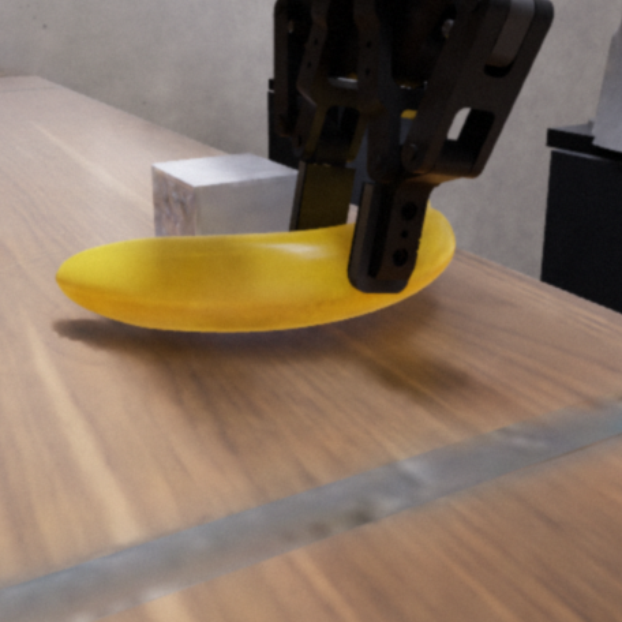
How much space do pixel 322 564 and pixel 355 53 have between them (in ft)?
0.563

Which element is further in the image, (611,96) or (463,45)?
(611,96)

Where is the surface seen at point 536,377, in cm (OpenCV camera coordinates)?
(7.5, 2.1, 28.5)

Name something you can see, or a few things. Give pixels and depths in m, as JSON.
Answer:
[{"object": "yellow banana", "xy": [138, 278], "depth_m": 0.287}]

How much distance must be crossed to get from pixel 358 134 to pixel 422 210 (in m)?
0.056

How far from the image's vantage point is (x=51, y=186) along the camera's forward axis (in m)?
0.547

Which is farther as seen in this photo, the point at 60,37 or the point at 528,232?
the point at 528,232

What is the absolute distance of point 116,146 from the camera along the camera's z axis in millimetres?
686

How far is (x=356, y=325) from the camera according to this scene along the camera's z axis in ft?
1.063

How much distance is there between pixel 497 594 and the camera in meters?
0.188

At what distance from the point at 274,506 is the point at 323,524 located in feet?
0.046

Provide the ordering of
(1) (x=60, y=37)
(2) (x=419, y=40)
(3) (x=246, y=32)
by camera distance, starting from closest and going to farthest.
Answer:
1. (2) (x=419, y=40)
2. (1) (x=60, y=37)
3. (3) (x=246, y=32)

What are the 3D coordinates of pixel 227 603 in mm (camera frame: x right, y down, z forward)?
(-18, 63, 182)

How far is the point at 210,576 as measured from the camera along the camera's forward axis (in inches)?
7.46

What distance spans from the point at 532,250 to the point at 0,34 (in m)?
1.307

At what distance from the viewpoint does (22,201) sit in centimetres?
50.8

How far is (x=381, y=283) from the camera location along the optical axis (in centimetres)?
28.6

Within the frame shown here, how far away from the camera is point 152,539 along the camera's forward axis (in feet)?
0.659
